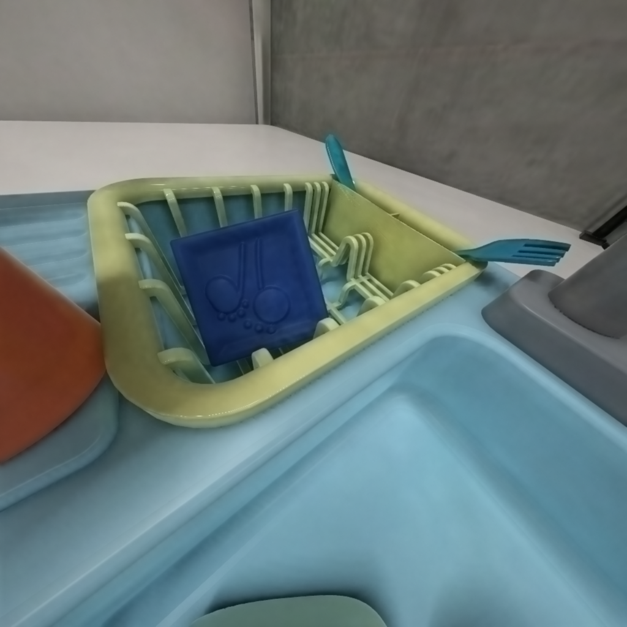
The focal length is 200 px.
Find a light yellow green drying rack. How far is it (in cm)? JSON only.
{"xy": [357, 226], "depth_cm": 16.2}
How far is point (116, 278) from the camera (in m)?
0.064
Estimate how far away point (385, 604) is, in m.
0.072
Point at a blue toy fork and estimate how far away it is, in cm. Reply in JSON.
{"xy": [488, 251], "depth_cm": 10.8}
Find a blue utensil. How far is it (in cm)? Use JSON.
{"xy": [335, 152], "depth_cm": 16.5}
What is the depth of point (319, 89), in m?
0.740
